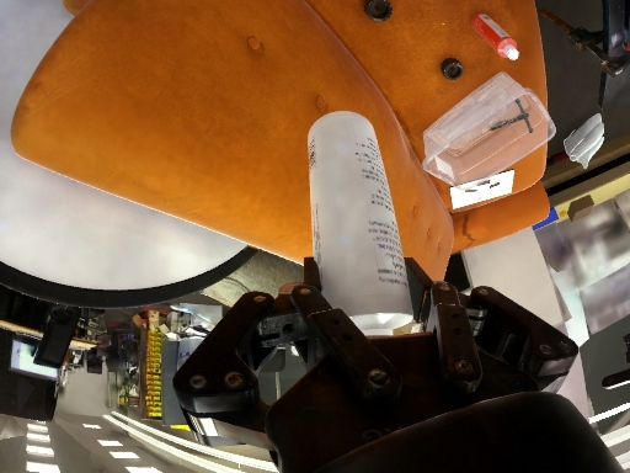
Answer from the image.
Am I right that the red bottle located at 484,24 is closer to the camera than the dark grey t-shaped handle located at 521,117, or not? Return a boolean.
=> true
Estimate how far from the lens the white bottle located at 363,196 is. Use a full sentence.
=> From the lens, the white bottle located at 363,196 is about 6.1 inches away.
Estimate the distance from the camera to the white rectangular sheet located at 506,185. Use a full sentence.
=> The distance between the lens and the white rectangular sheet located at 506,185 is 44.1 inches.
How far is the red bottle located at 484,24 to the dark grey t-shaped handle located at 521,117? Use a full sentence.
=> The distance of the red bottle located at 484,24 from the dark grey t-shaped handle located at 521,117 is about 15.0 inches.
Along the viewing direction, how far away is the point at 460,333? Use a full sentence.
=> In camera coordinates, the point at 460,333 has a depth of 3.4 inches.
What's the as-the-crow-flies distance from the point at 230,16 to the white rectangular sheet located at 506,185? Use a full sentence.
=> The distance separating the point at 230,16 and the white rectangular sheet located at 506,185 is roughly 49.2 inches.
